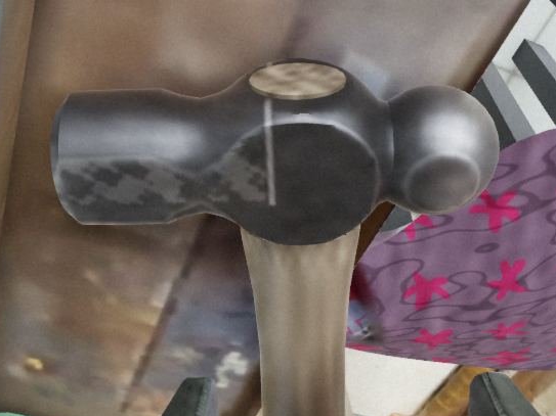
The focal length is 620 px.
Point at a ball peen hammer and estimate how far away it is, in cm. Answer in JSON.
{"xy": [308, 154], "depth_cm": 8.8}
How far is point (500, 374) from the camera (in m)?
0.101
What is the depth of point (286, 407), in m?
0.134
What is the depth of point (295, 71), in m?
0.092
